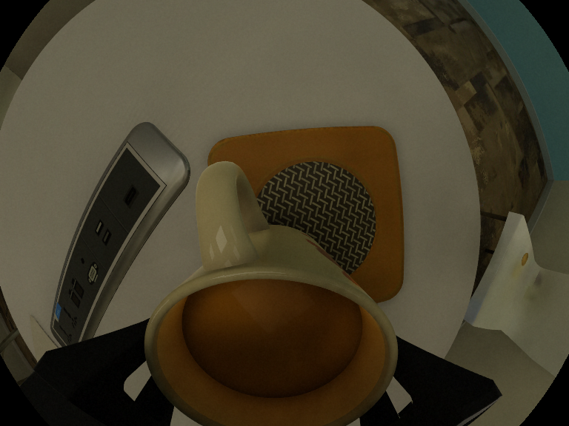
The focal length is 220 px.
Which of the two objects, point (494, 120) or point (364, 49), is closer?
point (364, 49)

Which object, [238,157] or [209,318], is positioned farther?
[238,157]

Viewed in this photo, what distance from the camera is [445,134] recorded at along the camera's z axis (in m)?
0.164

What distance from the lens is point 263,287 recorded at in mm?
76

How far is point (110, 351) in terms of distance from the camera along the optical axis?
0.039 meters

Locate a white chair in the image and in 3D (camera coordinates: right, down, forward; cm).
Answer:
[508,274], at (86.4, 23.9, 50.0)

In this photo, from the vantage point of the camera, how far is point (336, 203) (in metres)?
0.163

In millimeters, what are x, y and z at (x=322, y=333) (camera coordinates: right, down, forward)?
(15, 49, 78)

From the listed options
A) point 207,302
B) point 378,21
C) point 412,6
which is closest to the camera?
point 207,302

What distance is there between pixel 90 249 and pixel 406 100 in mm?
340

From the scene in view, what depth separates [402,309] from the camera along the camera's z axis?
176 mm

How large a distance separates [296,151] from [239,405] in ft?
0.532

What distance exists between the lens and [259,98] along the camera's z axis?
0.520 ft

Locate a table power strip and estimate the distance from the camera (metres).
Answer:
[120, 214], 0.158 metres

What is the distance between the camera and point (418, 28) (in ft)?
2.725

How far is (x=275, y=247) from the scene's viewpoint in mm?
70

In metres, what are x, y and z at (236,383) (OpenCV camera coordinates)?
(-0.022, 0.079, 0.079)

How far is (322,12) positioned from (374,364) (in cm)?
27.2

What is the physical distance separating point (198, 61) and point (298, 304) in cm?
20.5
